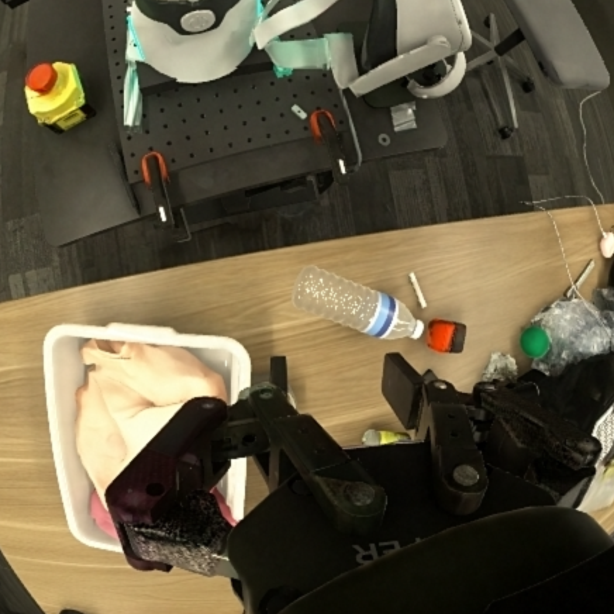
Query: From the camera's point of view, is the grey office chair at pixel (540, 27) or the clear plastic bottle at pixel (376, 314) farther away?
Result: The grey office chair.
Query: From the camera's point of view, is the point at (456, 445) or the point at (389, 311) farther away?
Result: The point at (389, 311).
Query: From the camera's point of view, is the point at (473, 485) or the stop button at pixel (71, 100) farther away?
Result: The stop button at pixel (71, 100).
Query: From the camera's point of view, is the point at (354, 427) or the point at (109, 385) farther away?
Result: The point at (354, 427).
